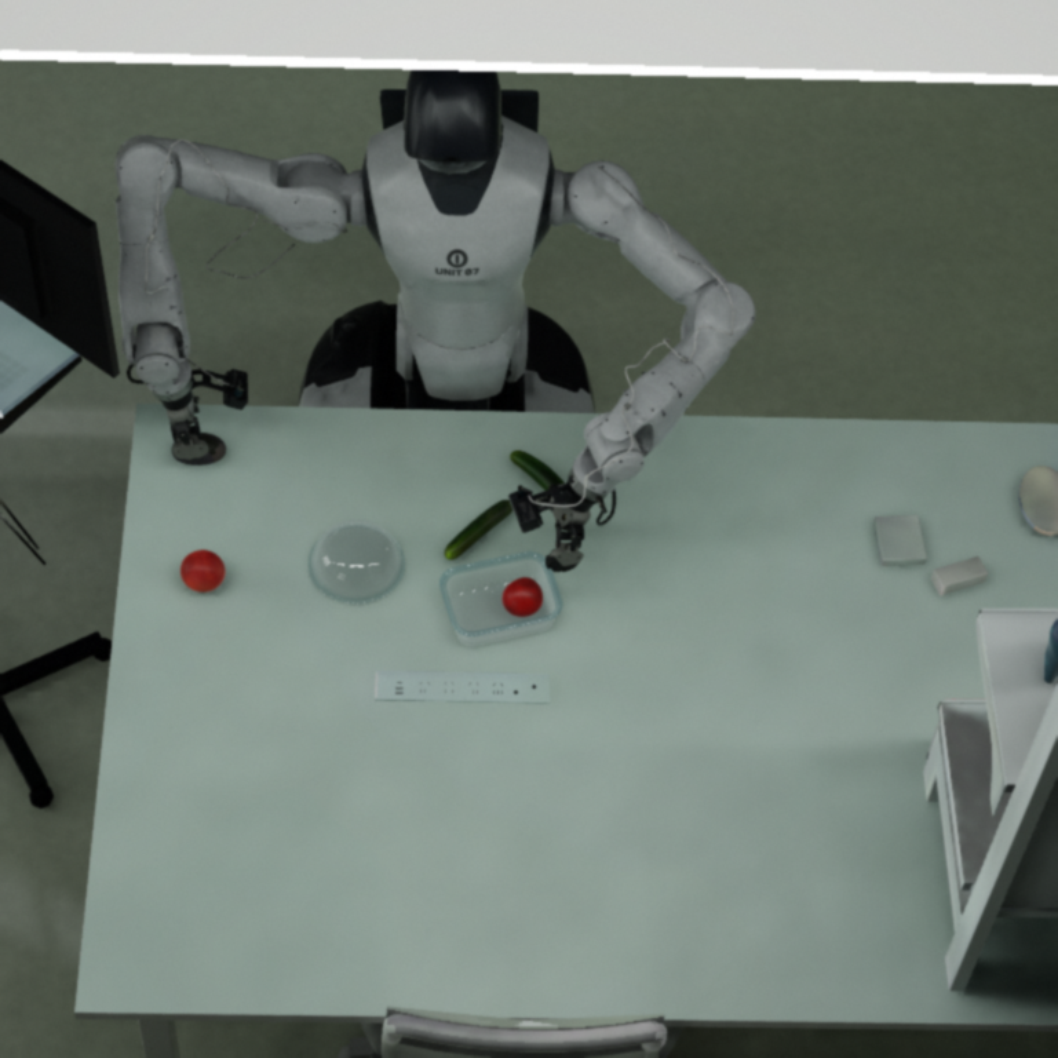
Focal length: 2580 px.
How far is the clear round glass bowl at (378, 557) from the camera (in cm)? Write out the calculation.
Physical size ≈ 15.6 cm
Edge pixels: (325, 531), (388, 595)
Apparent size = √((388 - 325)² + (595 - 531)²) = 90 px
Depth = focal length · physical size / apparent size = 2580 · 15.6 / 90 = 447.2 cm
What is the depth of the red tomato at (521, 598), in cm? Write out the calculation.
Physical size ≈ 7.0 cm
Edge pixels: (508, 612), (537, 583)
Apparent size = √((537 - 508)² + (612 - 583)²) = 41 px
Depth = focal length · physical size / apparent size = 2580 · 7.0 / 41 = 440.5 cm
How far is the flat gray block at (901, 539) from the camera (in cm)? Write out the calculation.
Physical size ≈ 8.4 cm
Edge pixels: (876, 542), (922, 538)
Apparent size = √((922 - 876)² + (542 - 538)²) = 46 px
Depth = focal length · physical size / apparent size = 2580 · 8.4 / 46 = 471.1 cm
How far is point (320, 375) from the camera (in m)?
5.30
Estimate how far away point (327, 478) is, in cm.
464.0
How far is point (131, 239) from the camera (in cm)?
431.8
